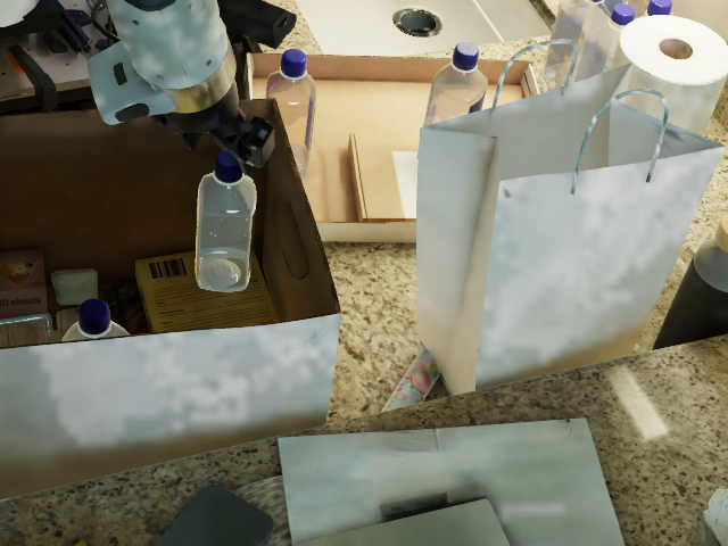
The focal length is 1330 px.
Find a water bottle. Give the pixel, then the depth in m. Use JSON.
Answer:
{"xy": [222, 250], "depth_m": 1.456}

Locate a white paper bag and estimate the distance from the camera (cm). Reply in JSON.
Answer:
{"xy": [514, 257], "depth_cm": 126.9}

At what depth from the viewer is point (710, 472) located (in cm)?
132.7

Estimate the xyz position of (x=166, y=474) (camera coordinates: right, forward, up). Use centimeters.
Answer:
(-18.5, 125.0, -19.0)

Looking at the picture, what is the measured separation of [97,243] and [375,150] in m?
0.41

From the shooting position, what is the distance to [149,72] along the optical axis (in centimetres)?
114.3

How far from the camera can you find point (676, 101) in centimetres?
150.7

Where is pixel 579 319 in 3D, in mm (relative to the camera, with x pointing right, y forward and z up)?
(225, 1390, -48)

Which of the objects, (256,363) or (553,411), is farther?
(553,411)

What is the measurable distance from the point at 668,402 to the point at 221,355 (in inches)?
18.87

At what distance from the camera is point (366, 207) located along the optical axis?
1652 mm

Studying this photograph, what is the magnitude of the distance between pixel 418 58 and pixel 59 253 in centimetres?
60.9

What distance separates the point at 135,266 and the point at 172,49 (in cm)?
48.6

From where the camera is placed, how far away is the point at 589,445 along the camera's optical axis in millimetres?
1321

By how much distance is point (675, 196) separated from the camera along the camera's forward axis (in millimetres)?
1279

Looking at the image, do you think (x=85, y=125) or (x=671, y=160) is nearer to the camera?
(x=671, y=160)

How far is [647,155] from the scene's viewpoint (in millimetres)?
1293

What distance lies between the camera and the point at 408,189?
1.69 m
